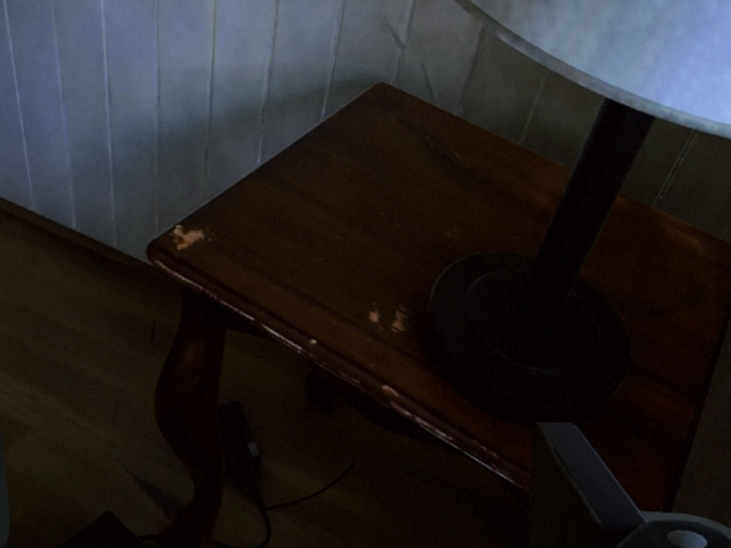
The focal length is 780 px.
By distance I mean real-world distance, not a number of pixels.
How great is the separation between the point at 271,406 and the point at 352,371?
0.61 metres

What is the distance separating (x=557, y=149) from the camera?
34.15 inches

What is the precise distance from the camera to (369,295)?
599mm

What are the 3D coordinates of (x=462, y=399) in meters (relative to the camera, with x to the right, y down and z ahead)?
(0.067, 0.087, 0.541)

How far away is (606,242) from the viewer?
0.70m

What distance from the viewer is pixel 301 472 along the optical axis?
1059mm

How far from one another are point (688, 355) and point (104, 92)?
2.774 ft

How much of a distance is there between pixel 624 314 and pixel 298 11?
51.3cm

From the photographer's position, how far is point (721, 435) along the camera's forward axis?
33.19 inches

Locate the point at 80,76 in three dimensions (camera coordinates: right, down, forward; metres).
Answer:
(-0.399, -0.277, 1.094)

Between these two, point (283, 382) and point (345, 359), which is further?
point (283, 382)

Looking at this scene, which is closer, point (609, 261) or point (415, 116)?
point (609, 261)

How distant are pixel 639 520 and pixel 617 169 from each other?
39.5 centimetres

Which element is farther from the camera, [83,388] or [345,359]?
[83,388]

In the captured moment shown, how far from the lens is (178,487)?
101.2 cm

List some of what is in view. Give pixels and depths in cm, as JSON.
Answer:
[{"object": "bedside table", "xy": [333, 221], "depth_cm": 65.6}]

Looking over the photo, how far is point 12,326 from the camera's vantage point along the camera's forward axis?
1.16 metres

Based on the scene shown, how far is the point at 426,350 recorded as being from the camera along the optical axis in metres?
0.57
